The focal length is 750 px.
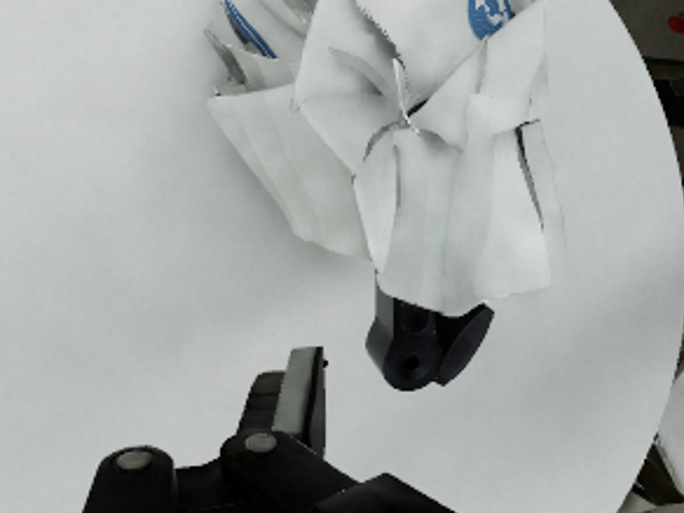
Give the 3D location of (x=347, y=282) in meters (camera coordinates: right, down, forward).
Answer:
(0.004, 0.019, 0.546)

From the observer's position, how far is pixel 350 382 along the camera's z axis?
0.573m

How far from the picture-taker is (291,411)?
0.125 meters

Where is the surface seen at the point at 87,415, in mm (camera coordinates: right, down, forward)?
(-188, 119, 526)

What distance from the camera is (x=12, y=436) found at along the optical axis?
51.6 centimetres

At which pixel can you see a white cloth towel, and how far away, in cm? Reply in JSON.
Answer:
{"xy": [406, 24], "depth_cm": 22.4}

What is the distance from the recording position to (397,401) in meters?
0.589

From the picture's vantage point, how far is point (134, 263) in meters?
0.502

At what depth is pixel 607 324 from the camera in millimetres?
622

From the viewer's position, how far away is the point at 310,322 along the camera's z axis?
54.8cm

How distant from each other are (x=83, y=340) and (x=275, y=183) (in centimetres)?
19.6

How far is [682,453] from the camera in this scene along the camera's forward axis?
43.90 inches

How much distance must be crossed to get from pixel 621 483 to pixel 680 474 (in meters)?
0.545
